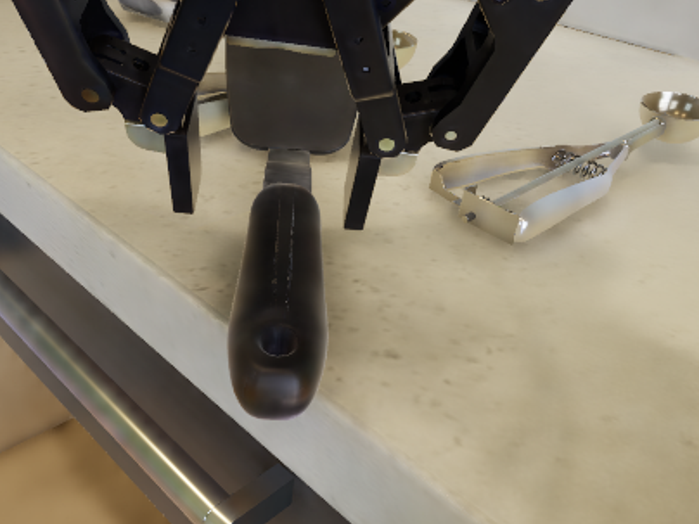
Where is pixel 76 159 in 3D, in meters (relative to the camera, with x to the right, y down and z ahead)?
(-0.123, -0.046, 0.294)

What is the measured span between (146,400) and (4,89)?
189 millimetres

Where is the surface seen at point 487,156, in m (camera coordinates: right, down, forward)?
(0.068, -0.052, 0.325)

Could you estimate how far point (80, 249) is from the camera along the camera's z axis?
0.870 ft

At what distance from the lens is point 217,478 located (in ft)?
0.996

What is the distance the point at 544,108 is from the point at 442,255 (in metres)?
0.241

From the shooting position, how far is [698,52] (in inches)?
25.73

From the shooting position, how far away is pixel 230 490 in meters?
0.298

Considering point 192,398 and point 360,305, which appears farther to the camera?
point 192,398

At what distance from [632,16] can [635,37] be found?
2.1 centimetres

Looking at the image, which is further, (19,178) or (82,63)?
(19,178)

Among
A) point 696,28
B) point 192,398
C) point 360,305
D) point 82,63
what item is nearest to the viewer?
point 82,63

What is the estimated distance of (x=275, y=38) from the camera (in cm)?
17.1

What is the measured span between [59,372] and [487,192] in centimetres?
21.7

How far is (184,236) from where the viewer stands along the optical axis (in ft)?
0.815

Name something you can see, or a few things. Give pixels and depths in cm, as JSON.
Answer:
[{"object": "spatula", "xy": [286, 343], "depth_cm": 17.2}, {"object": "silver scoop", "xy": [684, 109], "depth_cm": 39.8}]

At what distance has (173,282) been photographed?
0.222 meters

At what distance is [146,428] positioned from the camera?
259 mm
